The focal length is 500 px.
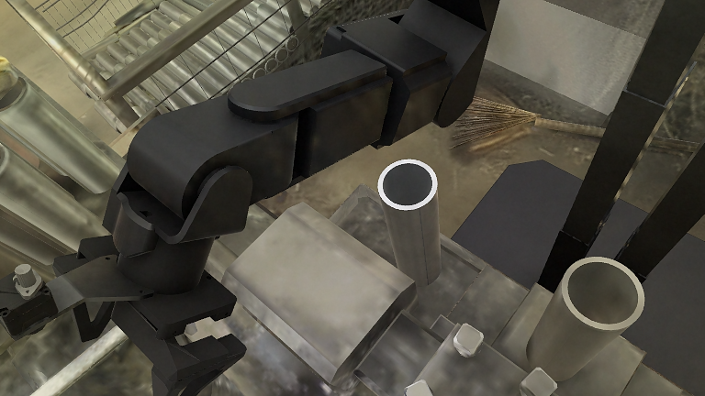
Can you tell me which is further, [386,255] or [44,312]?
[386,255]

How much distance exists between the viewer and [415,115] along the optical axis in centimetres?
46.4

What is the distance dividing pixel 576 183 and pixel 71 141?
1.12m

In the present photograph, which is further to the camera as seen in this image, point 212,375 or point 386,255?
point 386,255

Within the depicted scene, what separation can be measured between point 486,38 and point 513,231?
2.652 feet

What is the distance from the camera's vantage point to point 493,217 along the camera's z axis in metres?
1.24

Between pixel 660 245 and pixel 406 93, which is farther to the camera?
pixel 660 245

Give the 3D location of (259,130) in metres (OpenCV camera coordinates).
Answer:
(-0.061, -0.044, 0.326)

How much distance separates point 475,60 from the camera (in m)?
0.50

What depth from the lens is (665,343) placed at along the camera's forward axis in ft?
3.40

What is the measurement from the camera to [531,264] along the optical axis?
1.17 meters

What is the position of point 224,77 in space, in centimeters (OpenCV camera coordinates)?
(-37.0, -34.9, 143.3)

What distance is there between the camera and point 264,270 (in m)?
0.43

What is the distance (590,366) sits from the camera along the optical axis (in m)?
0.42

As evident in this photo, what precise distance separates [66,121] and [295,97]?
0.36 metres

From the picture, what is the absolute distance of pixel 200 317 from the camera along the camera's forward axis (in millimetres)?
329

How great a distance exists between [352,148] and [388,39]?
0.12m
